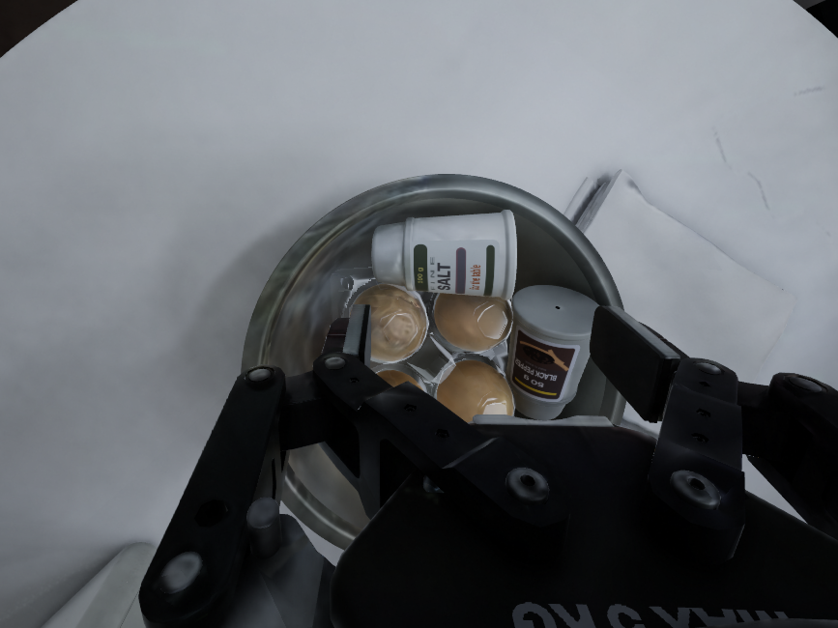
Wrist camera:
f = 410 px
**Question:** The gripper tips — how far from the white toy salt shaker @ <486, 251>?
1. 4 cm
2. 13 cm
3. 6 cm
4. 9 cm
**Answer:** 1

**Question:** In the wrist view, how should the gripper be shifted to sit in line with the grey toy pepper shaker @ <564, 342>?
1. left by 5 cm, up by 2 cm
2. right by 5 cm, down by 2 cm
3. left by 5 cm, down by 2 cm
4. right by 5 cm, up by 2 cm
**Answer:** 2

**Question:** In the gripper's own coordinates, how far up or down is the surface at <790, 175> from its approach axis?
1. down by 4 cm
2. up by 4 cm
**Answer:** 2

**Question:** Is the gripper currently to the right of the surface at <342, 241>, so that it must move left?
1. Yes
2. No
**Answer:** 1

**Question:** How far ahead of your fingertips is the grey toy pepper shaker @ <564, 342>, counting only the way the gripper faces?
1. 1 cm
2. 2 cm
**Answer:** 2

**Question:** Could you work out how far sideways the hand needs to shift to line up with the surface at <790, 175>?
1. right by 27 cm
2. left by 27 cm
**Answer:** 1

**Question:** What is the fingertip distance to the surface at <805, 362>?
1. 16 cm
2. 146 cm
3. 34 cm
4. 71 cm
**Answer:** 3

